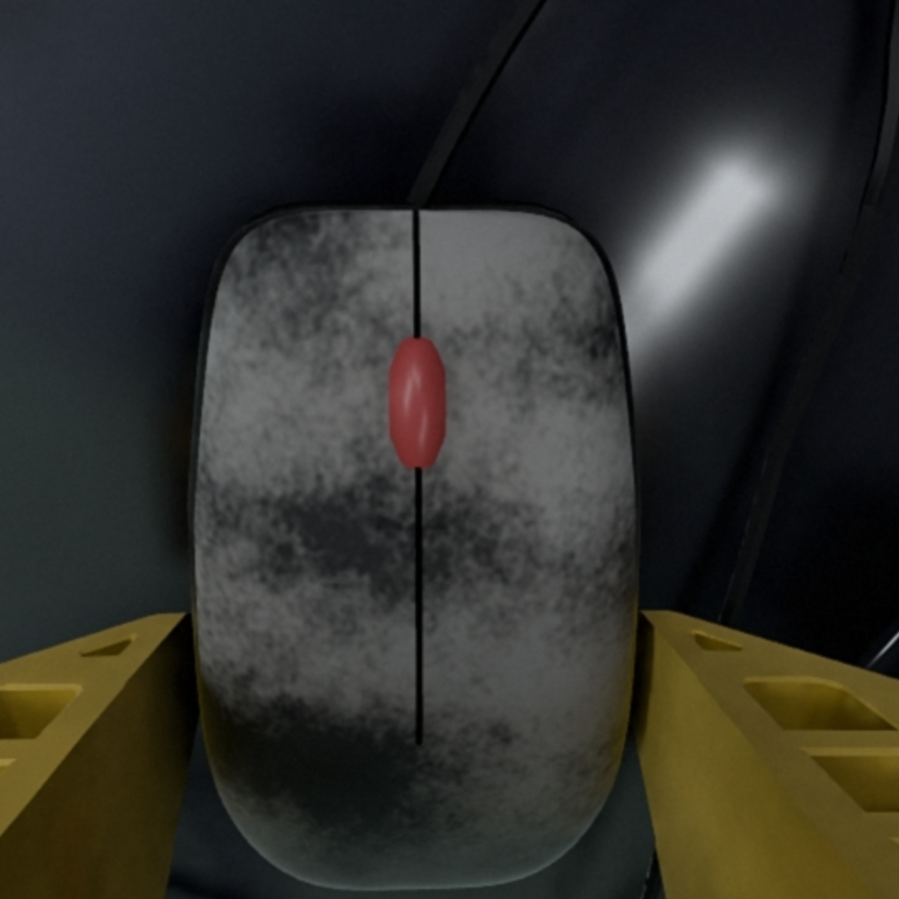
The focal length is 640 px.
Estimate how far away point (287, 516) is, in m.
0.068
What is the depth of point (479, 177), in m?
0.087
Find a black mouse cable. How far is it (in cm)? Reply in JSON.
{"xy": [896, 49], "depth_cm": 7.9}
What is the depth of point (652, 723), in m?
0.083
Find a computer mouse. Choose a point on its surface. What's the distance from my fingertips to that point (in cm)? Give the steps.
Where the fingertips would meet: pixel (414, 633), depth ≈ 9.2 cm
Computer mouse: pixel (449, 527), depth ≈ 6.9 cm
Ahead = object depth − fingertip depth = 6.9 − 9.2 = -2.3 cm
Right of the fingertips ≈ 0.4 cm
Down from the fingertips ≈ -1.9 cm
Straight-line distance = √(ahead² + right² + down²) = √((-2.3)² + 0.4² + (-1.9)²) = 3.0 cm
